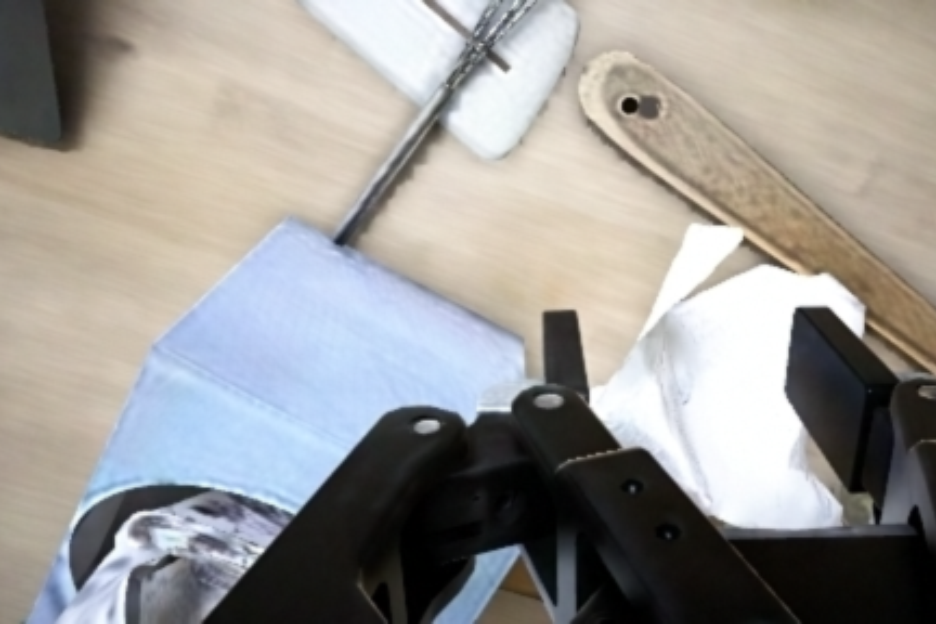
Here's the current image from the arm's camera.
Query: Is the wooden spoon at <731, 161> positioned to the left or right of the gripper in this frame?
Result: Right, no doubt.
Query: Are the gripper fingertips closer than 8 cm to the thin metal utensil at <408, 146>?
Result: No.
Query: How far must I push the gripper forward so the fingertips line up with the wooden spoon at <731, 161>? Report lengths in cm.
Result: The wooden spoon at <731, 161>: 15.0 cm.
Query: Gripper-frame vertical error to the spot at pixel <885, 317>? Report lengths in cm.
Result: It's 5.6 cm down in the gripper's frame.
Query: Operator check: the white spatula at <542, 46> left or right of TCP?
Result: Left, that's it.
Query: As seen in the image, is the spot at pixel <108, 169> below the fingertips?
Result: No.
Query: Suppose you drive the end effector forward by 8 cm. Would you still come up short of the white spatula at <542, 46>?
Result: Yes.
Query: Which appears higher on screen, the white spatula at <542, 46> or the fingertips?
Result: The white spatula at <542, 46> is higher in the picture.
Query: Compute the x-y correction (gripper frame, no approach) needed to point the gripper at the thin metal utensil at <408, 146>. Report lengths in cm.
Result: Go 7.6 cm left and 1.3 cm up.
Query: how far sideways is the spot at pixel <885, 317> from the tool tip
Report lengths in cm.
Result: I'd say 11.5 cm right.
